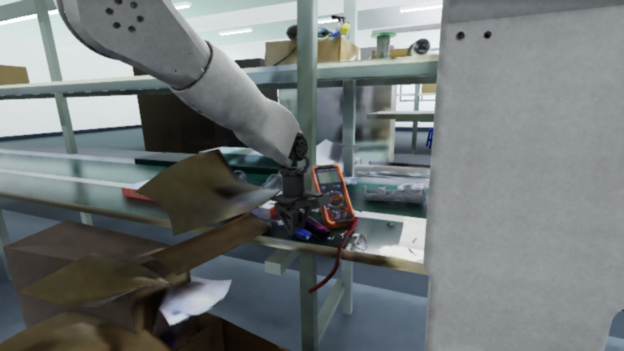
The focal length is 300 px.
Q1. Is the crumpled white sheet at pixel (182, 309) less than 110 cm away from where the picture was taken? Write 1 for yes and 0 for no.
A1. 1

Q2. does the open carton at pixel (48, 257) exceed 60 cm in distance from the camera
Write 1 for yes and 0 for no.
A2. 1

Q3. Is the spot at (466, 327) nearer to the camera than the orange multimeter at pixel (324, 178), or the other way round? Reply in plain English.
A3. Between the orange multimeter at pixel (324, 178) and the spot at (466, 327), the one more in the foreground is the spot at (466, 327).

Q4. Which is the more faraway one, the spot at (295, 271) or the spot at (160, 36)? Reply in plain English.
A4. As for the spot at (295, 271) and the spot at (160, 36), the farther away is the spot at (295, 271).

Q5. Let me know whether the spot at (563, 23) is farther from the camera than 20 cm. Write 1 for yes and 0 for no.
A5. 1

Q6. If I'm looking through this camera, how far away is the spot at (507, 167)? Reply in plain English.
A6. From the viewpoint of this photo, the spot at (507, 167) is 29 cm away.

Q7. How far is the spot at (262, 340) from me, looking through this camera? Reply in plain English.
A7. From the viewpoint of this photo, the spot at (262, 340) is 92 cm away.

